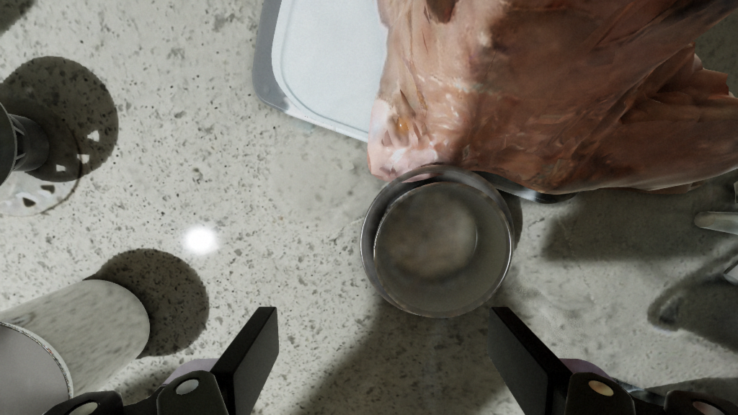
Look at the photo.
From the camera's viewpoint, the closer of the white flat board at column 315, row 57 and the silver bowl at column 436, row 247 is the white flat board.
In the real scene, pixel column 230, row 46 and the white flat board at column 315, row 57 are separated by 3 inches, point to point.
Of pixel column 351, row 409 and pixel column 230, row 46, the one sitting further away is pixel column 351, row 409.
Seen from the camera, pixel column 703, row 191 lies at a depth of 10 inches.
